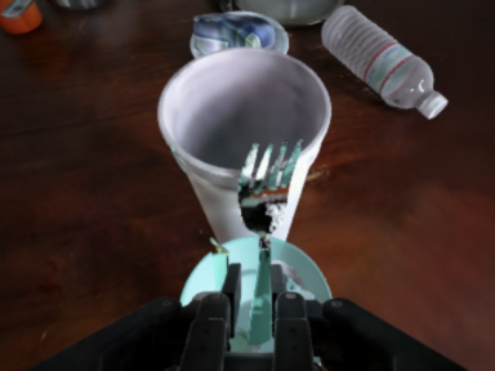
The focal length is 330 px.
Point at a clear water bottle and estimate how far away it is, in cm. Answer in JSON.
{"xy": [414, 86], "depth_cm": 39.5}
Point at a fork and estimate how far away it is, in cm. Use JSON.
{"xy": [257, 213], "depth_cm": 17.0}
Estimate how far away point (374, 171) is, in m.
0.39
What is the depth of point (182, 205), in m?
0.37
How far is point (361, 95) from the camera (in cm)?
45.5
